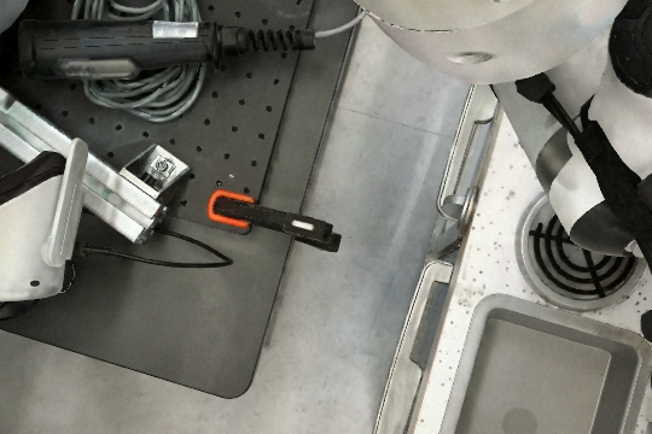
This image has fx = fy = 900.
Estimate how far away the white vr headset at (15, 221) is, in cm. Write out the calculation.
Physical size ≈ 9.6 cm
Edge pixels: (15, 170), (15, 301)
Size in the image = 301 - 170 = 131 px
Depth = focal length * physical size / size in the image = 900 * 9.6 / 131 = 66.0 cm
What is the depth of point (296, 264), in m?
1.503
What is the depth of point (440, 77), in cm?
152.2
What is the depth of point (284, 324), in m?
1.494
